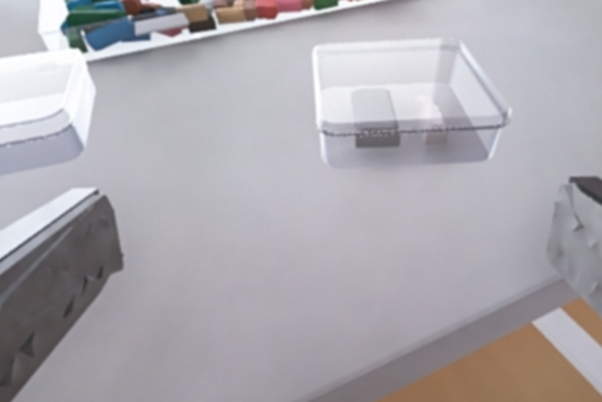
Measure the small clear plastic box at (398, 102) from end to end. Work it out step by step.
Physical size ≈ 5.6 cm
Opposite edges: (314, 107), (504, 98)
Apparent size = √((504 − 314)² + (107 − 98)²) = 190 px
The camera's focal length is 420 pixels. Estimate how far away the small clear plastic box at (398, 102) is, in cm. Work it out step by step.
Depth = focal length × physical size ÷ apparent size = 420 × 5.6 ÷ 190 = 12.4 cm
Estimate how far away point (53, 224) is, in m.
0.060
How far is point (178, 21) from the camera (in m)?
0.193
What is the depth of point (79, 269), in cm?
6.3
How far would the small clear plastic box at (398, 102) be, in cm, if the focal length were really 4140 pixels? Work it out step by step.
Depth = focal length × physical size ÷ apparent size = 4140 × 5.6 ÷ 190 = 122.0 cm
